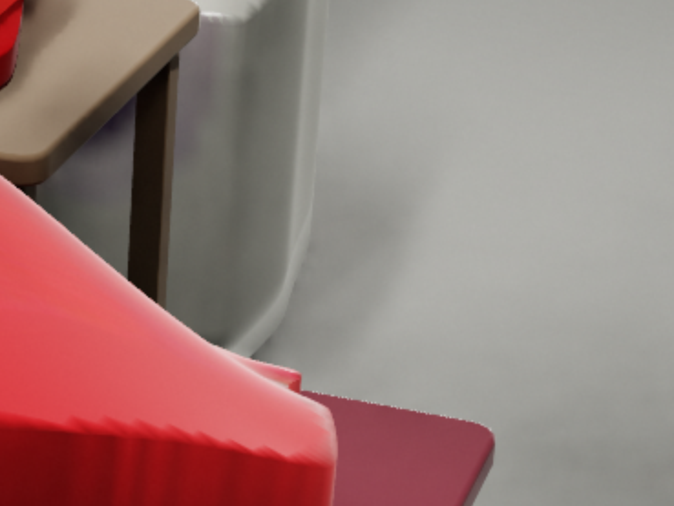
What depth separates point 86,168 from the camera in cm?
290.0

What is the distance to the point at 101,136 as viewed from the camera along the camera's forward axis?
2.881 metres

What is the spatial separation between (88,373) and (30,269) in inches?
5.08

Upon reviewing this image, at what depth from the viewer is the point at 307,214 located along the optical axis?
325.5 centimetres

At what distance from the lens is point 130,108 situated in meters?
2.863

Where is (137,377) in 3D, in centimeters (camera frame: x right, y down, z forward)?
(-9.1, 5.7, 137.9)

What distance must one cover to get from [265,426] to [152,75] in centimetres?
92.8

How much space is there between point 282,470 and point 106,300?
6.26 inches

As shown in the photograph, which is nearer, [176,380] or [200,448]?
[200,448]

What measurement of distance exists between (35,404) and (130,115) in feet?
5.325

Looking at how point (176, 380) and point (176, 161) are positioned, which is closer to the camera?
point (176, 380)

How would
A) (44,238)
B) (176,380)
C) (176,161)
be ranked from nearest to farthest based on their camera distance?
(176,380) < (44,238) < (176,161)

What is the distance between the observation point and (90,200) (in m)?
2.911

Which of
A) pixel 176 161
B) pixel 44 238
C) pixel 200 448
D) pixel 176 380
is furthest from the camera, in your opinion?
pixel 176 161

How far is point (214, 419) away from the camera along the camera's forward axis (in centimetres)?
138.8

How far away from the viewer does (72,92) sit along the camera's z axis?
7.327 ft

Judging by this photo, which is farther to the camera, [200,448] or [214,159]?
[214,159]

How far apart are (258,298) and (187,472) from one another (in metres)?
1.712

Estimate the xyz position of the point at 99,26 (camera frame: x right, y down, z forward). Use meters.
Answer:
(-0.187, -0.179, 2.372)

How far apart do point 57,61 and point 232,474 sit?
0.993 meters

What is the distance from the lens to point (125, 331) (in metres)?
1.451

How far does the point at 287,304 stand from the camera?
3159 mm

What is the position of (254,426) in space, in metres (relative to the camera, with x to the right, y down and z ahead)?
(-0.039, 0.082, 1.426)
